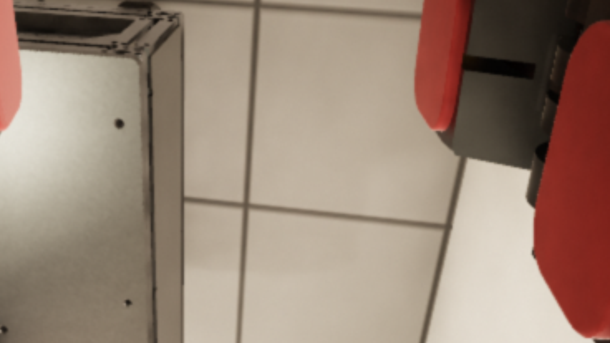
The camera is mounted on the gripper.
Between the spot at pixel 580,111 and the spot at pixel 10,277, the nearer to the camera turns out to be the spot at pixel 580,111.
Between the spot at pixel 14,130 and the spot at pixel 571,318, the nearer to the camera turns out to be the spot at pixel 571,318.
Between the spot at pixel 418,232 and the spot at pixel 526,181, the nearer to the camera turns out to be the spot at pixel 526,181.
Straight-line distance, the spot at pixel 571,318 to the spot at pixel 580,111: 2.5cm.
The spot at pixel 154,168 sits 64.7cm from the camera.
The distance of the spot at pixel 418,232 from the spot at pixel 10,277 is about 62.8cm.
